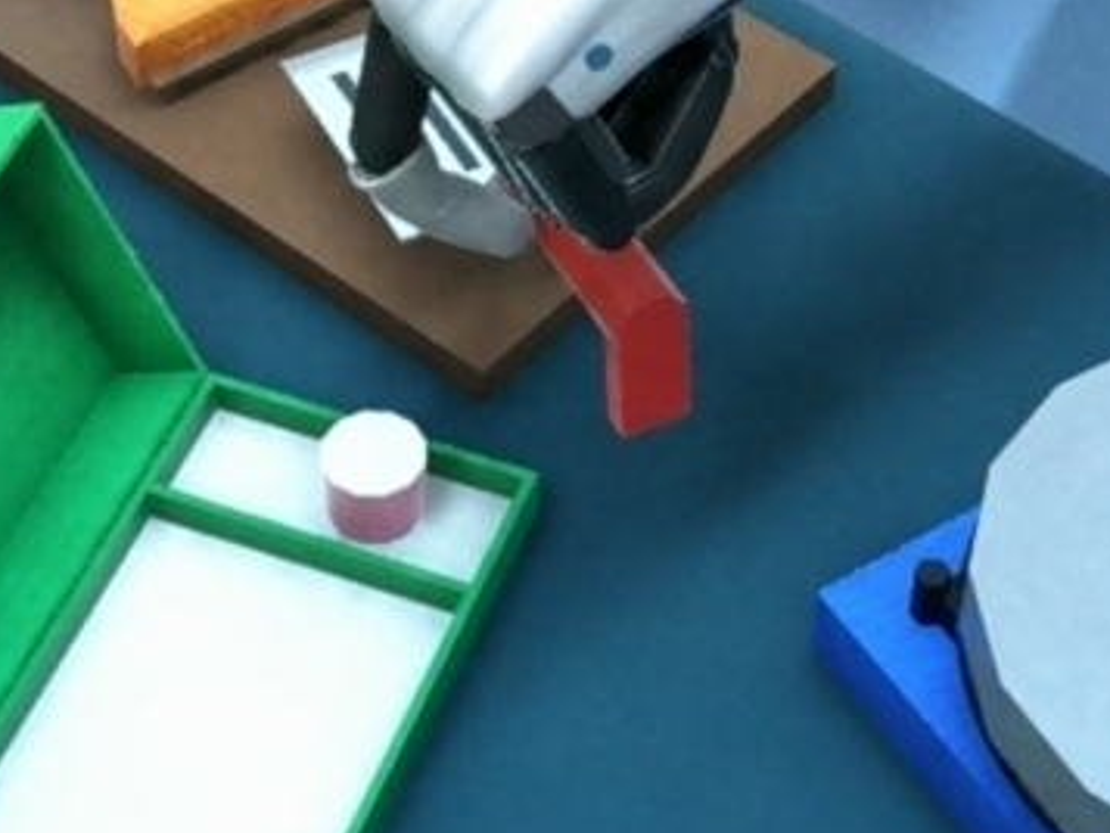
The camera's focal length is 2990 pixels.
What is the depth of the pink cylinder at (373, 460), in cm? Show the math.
Real size: about 3.2 cm
Edge pixels: (373, 413), (373, 543)
Size in the image = 543 - 413 = 130 px
Distance = focal length * real size / size in the image = 2990 * 3.2 / 130 = 73.6 cm
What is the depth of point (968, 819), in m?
0.696
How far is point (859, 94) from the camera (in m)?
0.884
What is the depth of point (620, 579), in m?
0.751
